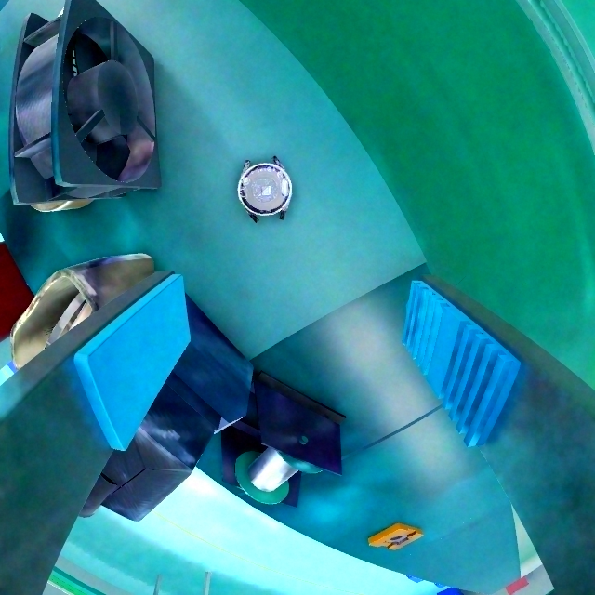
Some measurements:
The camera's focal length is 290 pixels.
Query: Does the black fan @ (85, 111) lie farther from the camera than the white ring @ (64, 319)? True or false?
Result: false
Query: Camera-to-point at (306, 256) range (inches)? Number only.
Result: 9.5
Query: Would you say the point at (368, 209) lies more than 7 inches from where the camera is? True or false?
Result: true
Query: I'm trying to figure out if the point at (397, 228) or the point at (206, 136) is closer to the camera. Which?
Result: point at (206, 136)
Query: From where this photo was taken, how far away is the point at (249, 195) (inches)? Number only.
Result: 8.6
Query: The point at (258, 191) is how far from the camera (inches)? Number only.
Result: 8.5
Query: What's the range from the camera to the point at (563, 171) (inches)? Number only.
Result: 8.7
